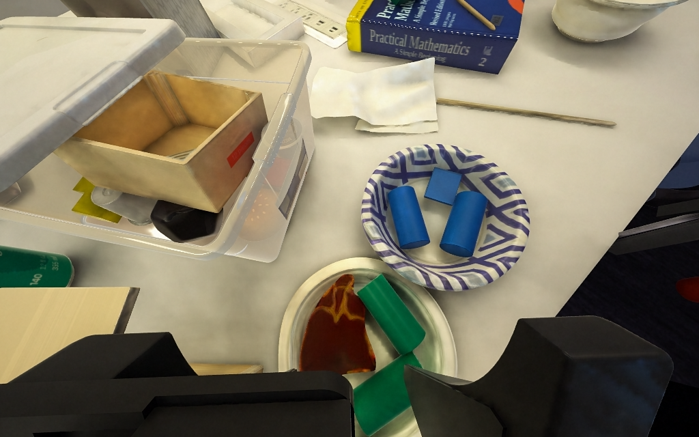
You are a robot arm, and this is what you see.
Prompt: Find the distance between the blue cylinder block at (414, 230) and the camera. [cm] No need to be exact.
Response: 19 centimetres from the camera.

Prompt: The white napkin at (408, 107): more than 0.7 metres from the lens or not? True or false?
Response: False

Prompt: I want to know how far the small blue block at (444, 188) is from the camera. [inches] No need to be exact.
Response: It's about 9 inches away.

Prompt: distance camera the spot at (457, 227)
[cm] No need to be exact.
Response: It's 19 centimetres away.

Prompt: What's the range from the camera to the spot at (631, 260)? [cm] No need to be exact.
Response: Somewhere near 86 centimetres.

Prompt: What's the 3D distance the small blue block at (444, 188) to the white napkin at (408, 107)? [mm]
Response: roughly 139 millimetres

